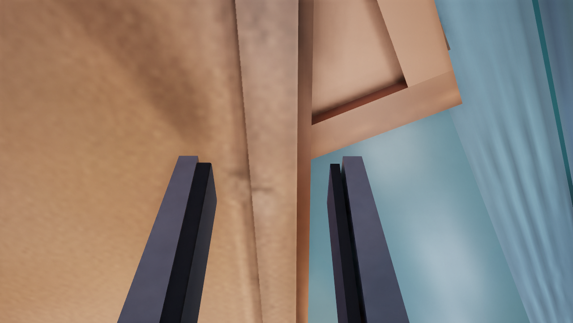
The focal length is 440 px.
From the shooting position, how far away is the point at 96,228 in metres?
0.13

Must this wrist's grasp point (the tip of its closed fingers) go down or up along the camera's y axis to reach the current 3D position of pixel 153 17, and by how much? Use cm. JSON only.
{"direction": "up", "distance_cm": 3.3}

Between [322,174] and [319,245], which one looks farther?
[319,245]

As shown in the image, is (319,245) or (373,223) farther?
(319,245)

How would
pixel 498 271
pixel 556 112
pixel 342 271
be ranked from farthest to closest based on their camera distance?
pixel 498 271
pixel 556 112
pixel 342 271

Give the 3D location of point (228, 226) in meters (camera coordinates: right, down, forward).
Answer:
(-0.017, 0.019, 0.129)

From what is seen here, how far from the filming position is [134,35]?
9.0cm

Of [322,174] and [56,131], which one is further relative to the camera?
[322,174]

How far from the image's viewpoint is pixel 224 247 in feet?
0.44

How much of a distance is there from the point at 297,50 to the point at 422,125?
0.334 ft

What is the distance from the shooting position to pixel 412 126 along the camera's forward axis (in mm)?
176

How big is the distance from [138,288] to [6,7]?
0.201 ft

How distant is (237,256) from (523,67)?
0.395ft

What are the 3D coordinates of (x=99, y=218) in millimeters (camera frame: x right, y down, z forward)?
(-54, 16, 127)

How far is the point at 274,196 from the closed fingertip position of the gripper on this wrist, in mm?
17

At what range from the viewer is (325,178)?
194mm

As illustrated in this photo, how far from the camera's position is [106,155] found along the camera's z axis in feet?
0.37

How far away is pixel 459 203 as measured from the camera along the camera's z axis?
0.20 m

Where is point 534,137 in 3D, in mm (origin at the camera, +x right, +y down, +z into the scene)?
(101, -10, 180)

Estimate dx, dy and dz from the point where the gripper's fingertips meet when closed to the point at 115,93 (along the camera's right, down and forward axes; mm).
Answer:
(-35, -20, 1)

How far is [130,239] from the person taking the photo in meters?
0.13

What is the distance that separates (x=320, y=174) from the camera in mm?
193

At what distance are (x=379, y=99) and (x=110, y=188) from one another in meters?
0.08

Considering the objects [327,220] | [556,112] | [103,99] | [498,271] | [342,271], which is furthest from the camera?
[498,271]

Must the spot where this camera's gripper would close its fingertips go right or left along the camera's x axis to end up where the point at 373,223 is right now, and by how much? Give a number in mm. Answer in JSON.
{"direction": "right", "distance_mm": 19}

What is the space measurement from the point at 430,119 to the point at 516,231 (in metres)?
0.09

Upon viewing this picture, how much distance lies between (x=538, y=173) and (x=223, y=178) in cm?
14.7
